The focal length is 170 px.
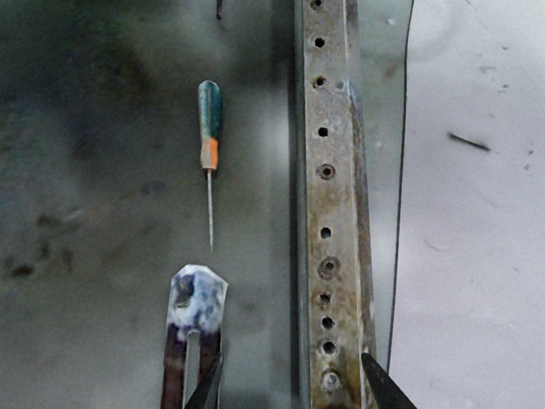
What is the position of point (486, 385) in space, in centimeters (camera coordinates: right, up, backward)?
(16.2, -13.7, -13.1)

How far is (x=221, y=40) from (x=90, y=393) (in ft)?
1.03

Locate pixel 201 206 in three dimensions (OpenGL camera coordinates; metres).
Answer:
(-0.061, -0.002, -0.147)

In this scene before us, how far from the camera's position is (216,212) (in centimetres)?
14.6

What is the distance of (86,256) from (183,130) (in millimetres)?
132

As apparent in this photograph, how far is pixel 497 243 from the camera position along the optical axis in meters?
0.14

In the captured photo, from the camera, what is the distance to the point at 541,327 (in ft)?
0.44

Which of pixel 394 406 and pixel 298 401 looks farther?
pixel 298 401

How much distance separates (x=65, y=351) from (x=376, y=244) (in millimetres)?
262

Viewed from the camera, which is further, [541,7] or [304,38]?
[541,7]

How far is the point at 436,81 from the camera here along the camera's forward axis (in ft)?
0.51

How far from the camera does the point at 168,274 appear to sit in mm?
141

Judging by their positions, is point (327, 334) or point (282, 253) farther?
point (282, 253)

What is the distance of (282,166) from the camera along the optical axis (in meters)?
0.15

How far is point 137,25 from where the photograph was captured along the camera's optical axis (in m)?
0.16

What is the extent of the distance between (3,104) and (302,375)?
33.7cm

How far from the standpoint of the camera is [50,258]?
143mm
